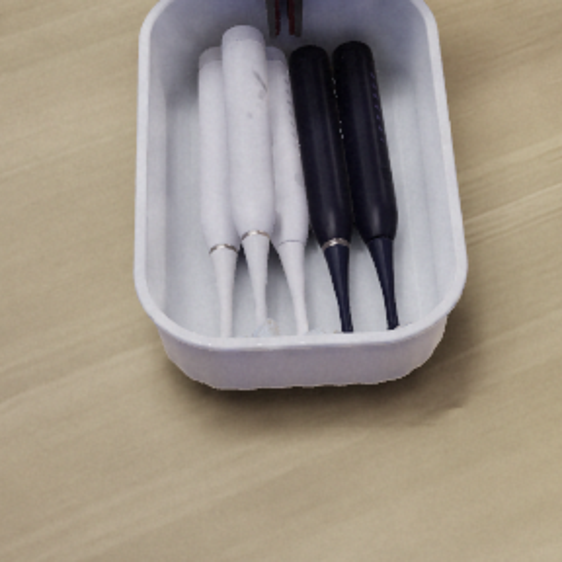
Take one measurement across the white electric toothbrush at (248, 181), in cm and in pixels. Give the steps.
True size ≈ 2.4 cm
Endpoints: (228, 183), (274, 180)
Apparent size = √((274 − 228)² + (183 − 180)²) = 46 px
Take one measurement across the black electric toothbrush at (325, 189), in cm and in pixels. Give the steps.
True size ≈ 2.3 cm
Endpoints: (306, 192), (349, 186)
Apparent size = √((349 − 306)² + (192 − 186)²) = 43 px
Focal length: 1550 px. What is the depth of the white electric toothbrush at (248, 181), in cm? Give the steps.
Depth = focal length × true size ÷ apparent size = 1550 × 2.4 ÷ 46 = 80.9 cm
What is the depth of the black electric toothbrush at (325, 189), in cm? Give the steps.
Depth = focal length × true size ÷ apparent size = 1550 × 2.3 ÷ 43 = 82.9 cm
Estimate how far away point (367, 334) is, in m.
0.72
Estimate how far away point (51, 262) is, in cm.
83.1
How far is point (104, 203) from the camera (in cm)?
85.4
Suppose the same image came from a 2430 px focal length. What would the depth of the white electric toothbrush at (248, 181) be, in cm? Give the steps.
Depth = focal length × true size ÷ apparent size = 2430 × 2.4 ÷ 46 = 126.8 cm
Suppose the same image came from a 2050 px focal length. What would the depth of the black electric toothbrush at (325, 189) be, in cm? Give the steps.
Depth = focal length × true size ÷ apparent size = 2050 × 2.3 ÷ 43 = 109.7 cm
